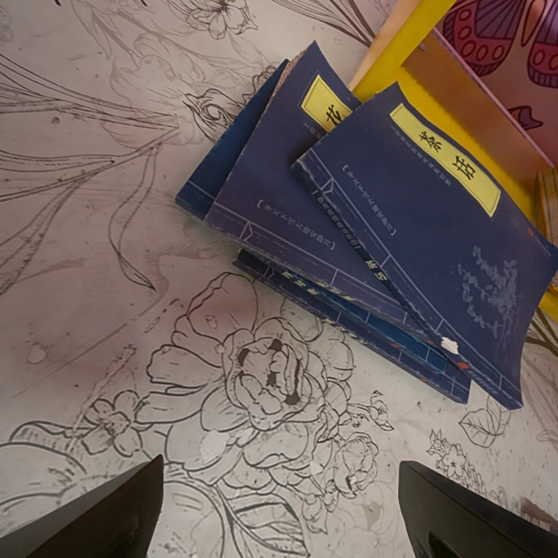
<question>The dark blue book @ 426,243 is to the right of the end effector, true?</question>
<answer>Yes</answer>
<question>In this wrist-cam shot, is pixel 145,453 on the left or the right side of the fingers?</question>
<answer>Left</answer>
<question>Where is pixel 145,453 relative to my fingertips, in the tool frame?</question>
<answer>5.5 centimeters left, 1.7 centimeters down and 3.5 centimeters forward</answer>
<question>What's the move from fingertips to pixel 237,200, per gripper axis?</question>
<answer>2.0 centimeters left, 8.9 centimeters up and 5.3 centimeters forward</answer>
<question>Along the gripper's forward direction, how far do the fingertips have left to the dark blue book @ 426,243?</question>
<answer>~7.9 centimeters</answer>
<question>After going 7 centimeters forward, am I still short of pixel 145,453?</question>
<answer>No</answer>
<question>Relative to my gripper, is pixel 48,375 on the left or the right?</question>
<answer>Left</answer>
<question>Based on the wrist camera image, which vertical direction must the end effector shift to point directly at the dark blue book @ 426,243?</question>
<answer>Up</answer>
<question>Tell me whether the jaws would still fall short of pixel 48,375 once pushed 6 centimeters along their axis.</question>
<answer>No</answer>
